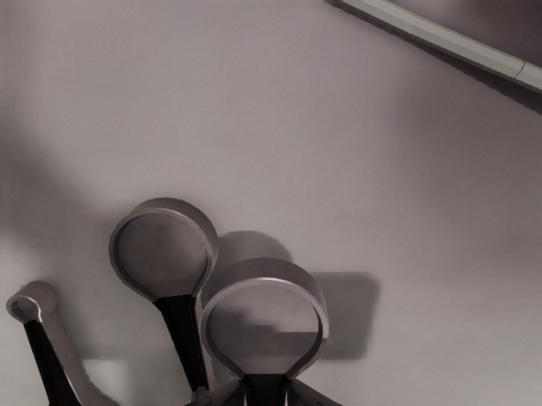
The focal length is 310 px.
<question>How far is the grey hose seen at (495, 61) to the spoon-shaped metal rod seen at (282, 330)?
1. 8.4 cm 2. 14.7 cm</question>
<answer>2.</answer>
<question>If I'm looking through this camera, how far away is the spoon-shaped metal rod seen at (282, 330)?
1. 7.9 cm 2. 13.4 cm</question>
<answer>2.</answer>
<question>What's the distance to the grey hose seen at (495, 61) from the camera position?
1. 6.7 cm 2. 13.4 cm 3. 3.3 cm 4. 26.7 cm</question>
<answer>2.</answer>
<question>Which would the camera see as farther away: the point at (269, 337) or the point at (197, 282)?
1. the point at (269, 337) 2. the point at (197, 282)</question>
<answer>2.</answer>
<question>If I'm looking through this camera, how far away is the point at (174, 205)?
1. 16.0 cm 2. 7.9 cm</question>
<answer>1.</answer>
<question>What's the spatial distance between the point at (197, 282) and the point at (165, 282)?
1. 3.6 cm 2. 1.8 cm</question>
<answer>2.</answer>
